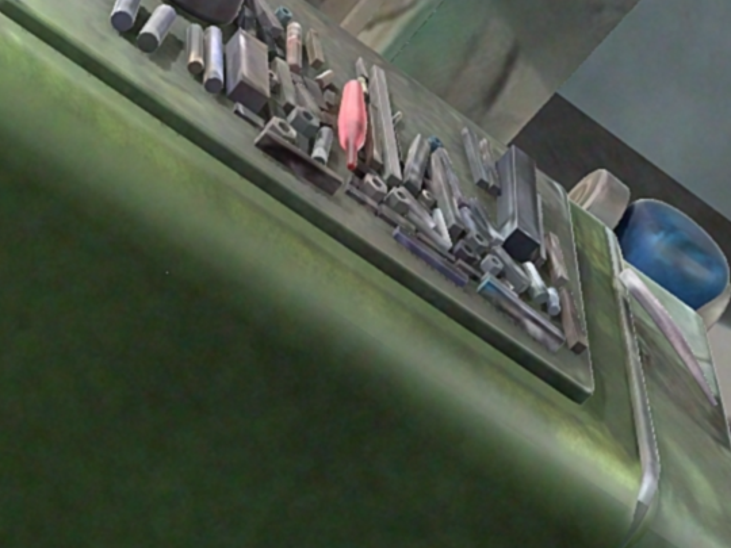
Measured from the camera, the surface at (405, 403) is 121 cm away.
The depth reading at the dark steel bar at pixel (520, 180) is 141 cm.
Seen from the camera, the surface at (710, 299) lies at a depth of 254 cm.
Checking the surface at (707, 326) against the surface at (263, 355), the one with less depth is the surface at (263, 355).
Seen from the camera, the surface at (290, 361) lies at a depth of 120 cm.
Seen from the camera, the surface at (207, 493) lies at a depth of 125 cm.
